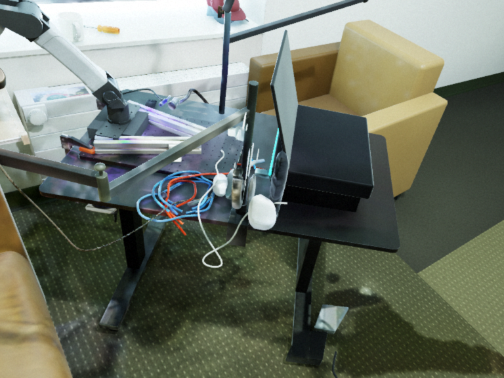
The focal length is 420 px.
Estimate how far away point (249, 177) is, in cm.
133.0
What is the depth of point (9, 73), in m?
1.636
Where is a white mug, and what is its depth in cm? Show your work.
Position in the image: (70, 23)
Opposite edges: (68, 11), (72, 42)
Apparent size = sqrt((72 - 68)**2 + (42 - 11)**2) = 31 px
True size ~ 12.9 cm
Depth = focal length * true size / apparent size = 420 * 12.9 / 31 = 174.8 cm
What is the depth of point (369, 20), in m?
2.337
